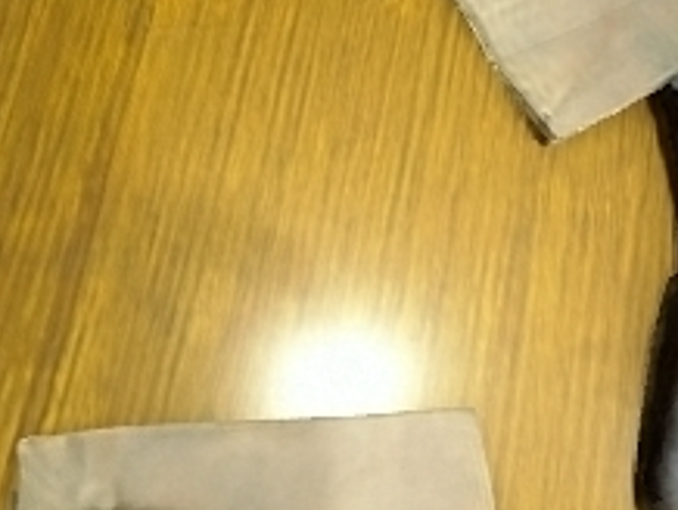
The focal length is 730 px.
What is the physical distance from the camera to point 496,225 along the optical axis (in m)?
0.30

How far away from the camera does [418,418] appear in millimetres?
270

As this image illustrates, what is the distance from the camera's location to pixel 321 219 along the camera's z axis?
0.28 m

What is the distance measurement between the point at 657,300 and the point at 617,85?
85 mm

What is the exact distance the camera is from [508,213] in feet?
0.99

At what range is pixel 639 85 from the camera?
0.32m

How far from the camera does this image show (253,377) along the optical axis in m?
0.26

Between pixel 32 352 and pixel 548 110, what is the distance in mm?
217

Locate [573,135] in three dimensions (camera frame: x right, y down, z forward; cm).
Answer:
(9.0, -4.7, 31.7)

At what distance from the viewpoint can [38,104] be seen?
0.859 ft

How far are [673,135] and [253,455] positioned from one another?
209mm

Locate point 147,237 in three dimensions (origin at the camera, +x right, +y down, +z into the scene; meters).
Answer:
(-0.071, -0.006, 0.261)

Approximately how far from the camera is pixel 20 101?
26.0 centimetres

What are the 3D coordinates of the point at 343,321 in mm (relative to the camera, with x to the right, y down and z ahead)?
(0, 25, 273)

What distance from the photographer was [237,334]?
26.2 centimetres

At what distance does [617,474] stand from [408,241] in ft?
0.37
